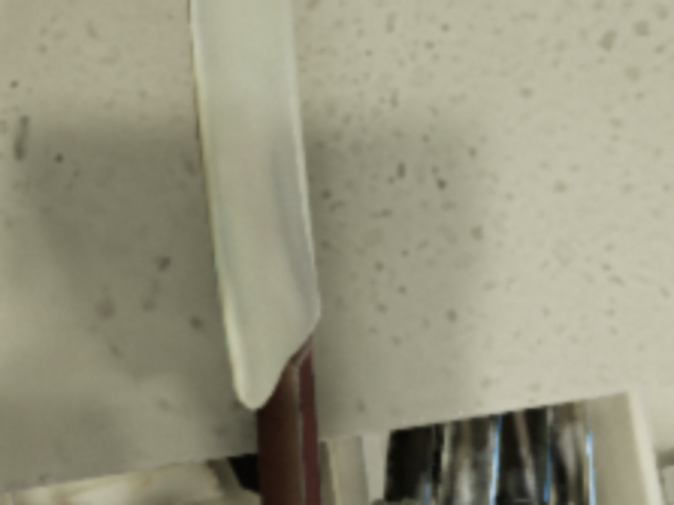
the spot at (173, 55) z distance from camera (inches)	8.4
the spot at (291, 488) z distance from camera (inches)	7.1
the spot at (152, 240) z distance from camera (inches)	8.1
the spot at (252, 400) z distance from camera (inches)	6.3
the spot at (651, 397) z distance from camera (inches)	13.6
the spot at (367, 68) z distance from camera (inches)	8.3
